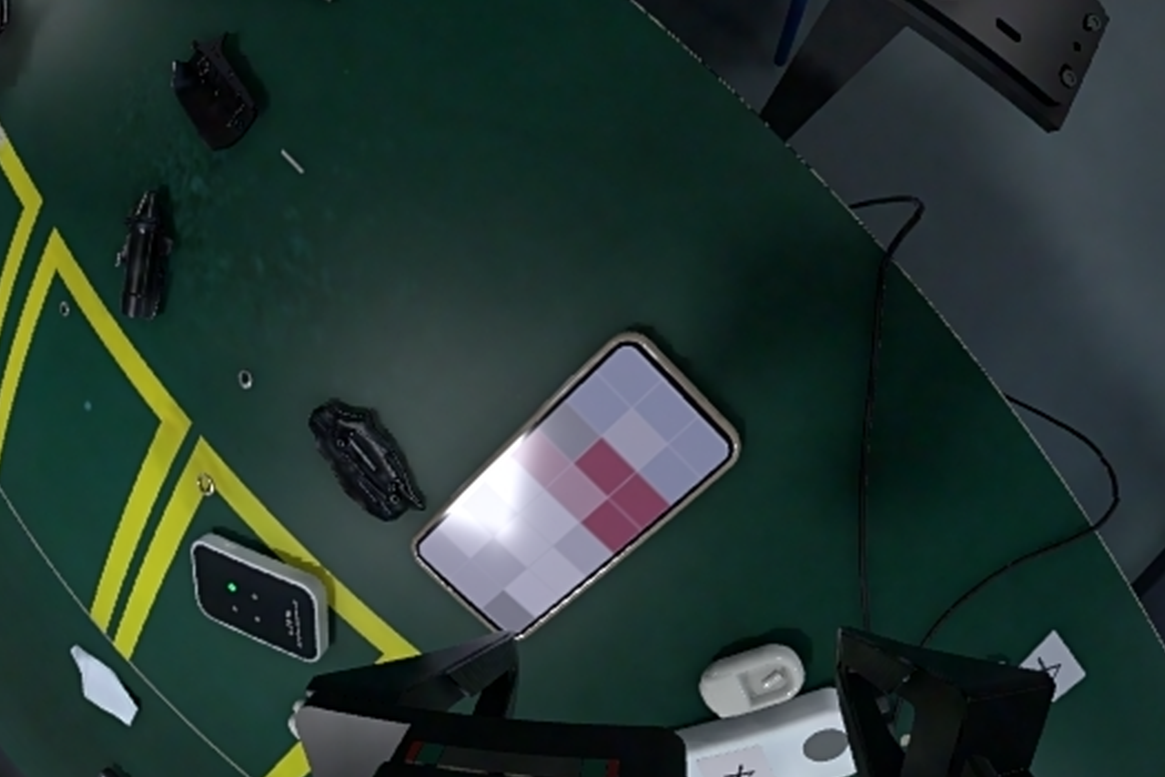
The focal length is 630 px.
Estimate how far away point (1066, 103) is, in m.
0.232
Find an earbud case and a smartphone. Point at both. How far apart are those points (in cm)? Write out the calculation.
Earbud case: at (735, 673), depth ≈ 30.4 cm
Smartphone: at (551, 505), depth ≈ 29.4 cm
Gap across the image ≈ 13.1 cm
Depth gap = 30.4 − 29.4 = 1.0 cm
Total distance = √(gap across the image² + depth gap²) = √(13.1² + 1.0²) = 13.1 cm
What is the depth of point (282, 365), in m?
0.293
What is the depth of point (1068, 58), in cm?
22.7
